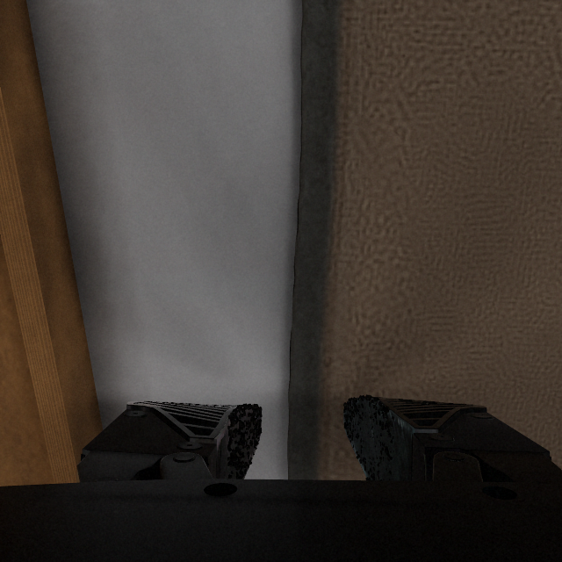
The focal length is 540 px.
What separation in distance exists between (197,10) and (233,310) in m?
0.09

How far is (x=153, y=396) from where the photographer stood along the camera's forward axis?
0.19 meters

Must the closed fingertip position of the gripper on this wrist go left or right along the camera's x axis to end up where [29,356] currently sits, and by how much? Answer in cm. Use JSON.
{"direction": "left", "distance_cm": 8.1}

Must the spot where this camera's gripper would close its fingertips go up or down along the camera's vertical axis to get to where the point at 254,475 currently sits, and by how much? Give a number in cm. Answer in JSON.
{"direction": "down", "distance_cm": 2.8}

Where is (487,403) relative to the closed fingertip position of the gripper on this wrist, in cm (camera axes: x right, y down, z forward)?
(6.4, -0.1, 0.7)

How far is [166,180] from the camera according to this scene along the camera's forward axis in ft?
0.55

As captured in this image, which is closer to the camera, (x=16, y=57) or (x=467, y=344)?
(x=16, y=57)

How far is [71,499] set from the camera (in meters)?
0.04

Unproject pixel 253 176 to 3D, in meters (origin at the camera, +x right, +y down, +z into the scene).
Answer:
(-0.009, -0.032, 0.166)

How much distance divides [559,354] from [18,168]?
175mm

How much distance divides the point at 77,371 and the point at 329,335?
0.271 feet

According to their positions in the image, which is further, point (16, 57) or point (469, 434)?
point (16, 57)

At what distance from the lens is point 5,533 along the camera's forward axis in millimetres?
39

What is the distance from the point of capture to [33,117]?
152mm

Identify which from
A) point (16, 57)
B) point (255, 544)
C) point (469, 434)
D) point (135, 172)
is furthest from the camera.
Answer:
point (135, 172)

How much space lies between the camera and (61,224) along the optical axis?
0.17 meters

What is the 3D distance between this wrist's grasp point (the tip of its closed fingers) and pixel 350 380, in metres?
0.02

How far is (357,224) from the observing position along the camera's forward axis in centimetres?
16.6

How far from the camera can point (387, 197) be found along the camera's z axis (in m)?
0.16

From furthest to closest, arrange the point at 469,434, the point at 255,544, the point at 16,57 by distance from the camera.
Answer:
the point at 16,57
the point at 469,434
the point at 255,544

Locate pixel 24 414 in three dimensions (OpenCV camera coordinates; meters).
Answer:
(-0.087, 0.045, 0.182)

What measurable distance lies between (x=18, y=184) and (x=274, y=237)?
0.245ft

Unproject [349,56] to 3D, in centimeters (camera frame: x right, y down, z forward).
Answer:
(1.9, -6.3, 15.1)

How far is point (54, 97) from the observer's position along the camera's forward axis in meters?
0.16

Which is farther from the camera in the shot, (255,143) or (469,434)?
(255,143)

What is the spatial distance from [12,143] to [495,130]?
0.13m

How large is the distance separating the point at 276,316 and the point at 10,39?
0.11 m
